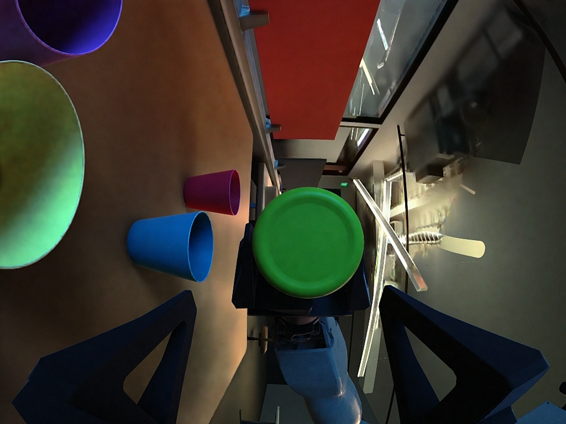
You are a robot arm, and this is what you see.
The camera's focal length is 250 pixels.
- real distance the blue plastic cup at (173, 250) to the pink plastic cup at (225, 185) (cm): 17.2
- real distance the point at (67, 206) to the green plastic cup at (307, 240) (cm): 11.9
- real distance the point at (224, 206) to the point at (310, 280) (cm): 29.3
